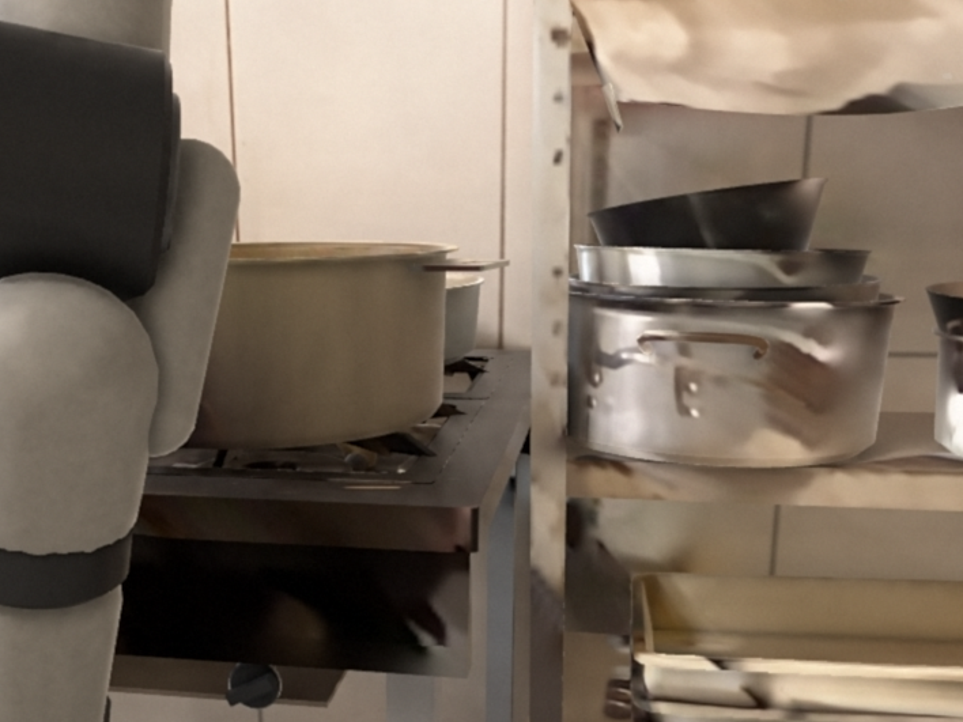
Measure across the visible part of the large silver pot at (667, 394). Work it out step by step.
True size ≈ 15.3 cm
Edge pixels: (735, 466), (736, 286)
Apparent size = √((736 − 735)² + (466 − 286)²) = 180 px
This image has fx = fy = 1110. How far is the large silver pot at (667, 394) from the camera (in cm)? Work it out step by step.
Depth = focal length × true size / apparent size = 1110 × 15.3 / 180 = 94.3 cm
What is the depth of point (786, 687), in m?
1.066
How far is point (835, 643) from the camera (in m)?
1.253
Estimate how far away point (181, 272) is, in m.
0.370
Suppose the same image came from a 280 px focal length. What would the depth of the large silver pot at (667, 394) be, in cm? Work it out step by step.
Depth = focal length × true size / apparent size = 280 × 15.3 / 180 = 23.8 cm
